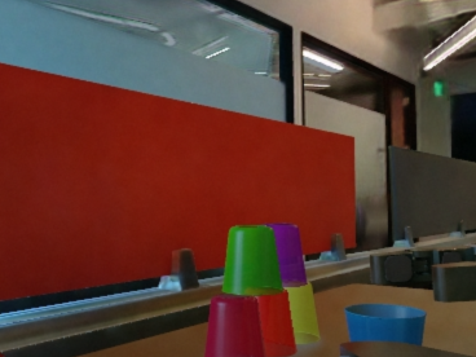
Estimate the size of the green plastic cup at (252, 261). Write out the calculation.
Real size ≈ 8.7 cm
Endpoints: (252, 225), (252, 296)
Apparent size = 296 - 225 = 71 px
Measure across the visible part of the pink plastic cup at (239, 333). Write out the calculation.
Real size ≈ 6.4 cm
Endpoints: (208, 330), (262, 336)
Apparent size = √((262 - 208)² + (336 - 330)²) = 54 px
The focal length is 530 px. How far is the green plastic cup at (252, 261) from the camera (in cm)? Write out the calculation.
Depth = focal length × real size / apparent size = 530 × 8.7 / 71 = 64.9 cm
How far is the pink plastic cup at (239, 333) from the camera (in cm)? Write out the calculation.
Depth = focal length × real size / apparent size = 530 × 6.4 / 54 = 62.8 cm
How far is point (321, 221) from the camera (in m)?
1.351
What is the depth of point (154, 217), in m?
0.903
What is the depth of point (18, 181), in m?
0.712
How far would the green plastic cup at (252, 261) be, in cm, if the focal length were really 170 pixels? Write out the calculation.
Depth = focal length × real size / apparent size = 170 × 8.7 / 71 = 20.8 cm
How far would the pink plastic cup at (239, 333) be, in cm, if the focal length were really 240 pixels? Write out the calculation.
Depth = focal length × real size / apparent size = 240 × 6.4 / 54 = 28.4 cm
